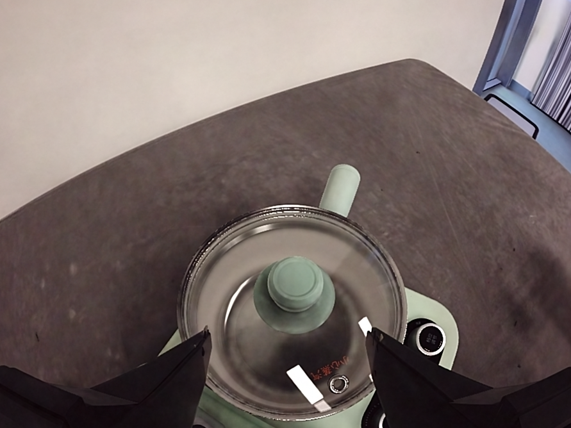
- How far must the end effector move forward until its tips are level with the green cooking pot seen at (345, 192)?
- 17.2 cm
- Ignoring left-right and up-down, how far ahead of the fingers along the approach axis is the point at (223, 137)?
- 41.4 cm
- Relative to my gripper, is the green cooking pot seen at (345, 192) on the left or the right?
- right
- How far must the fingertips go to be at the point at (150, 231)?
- 33.6 cm
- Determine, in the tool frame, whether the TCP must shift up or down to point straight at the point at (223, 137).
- up
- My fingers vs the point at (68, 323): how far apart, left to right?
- 29.0 cm left
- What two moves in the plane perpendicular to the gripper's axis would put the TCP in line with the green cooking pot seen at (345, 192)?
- 5.4 cm right and 4.3 cm up
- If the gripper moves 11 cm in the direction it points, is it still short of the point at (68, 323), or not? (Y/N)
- Y
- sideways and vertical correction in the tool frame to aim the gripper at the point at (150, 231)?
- 19.4 cm left and 2.3 cm down
